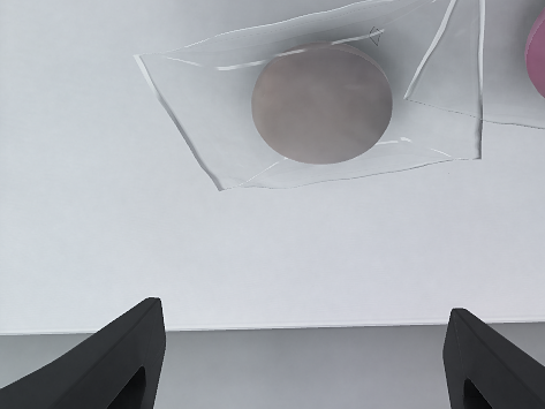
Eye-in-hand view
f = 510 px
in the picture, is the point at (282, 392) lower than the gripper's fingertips yes
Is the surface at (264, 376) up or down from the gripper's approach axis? down
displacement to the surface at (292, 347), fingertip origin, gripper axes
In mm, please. 7 left, then 138 down, then 131 forward
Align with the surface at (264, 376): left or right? left
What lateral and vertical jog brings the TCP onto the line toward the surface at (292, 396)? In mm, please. 7 left, then 150 down
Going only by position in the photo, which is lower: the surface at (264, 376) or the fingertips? the surface at (264, 376)
